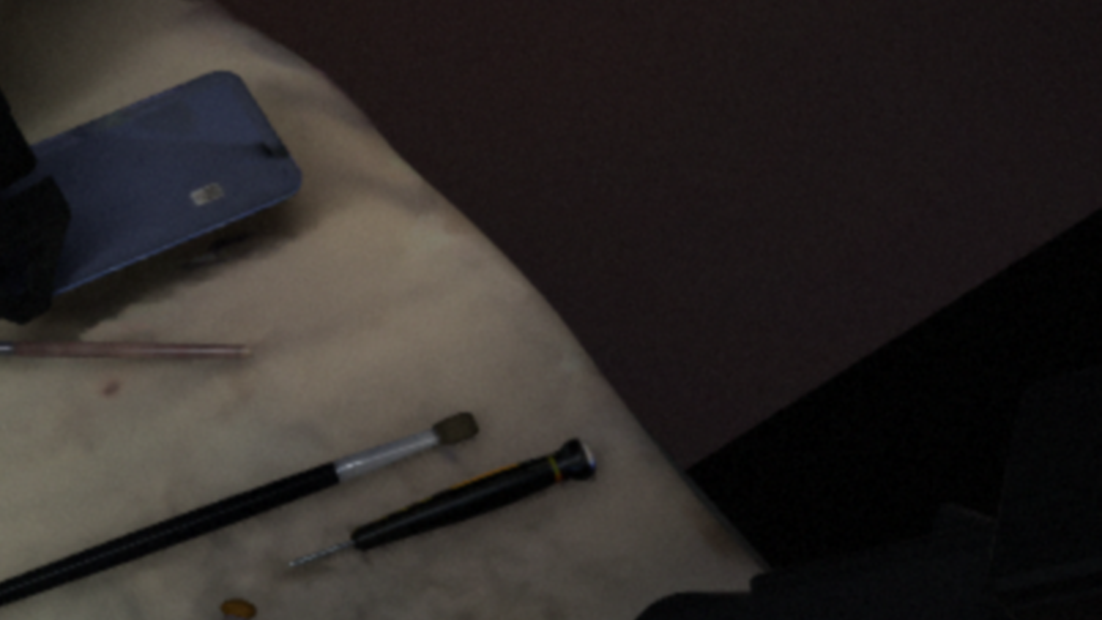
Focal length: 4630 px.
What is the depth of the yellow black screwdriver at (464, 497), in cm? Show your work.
Real size ≈ 10.3 cm
Endpoints: (350, 537), (593, 454)
Size in pixels = √((593 − 350)² + (537 − 454)²) = 257 px
Depth = focal length × real size / size in pixels = 4630 × 10.3 / 257 = 185.6 cm
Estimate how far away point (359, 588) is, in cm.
184.4
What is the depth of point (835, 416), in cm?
249.0
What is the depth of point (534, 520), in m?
1.859
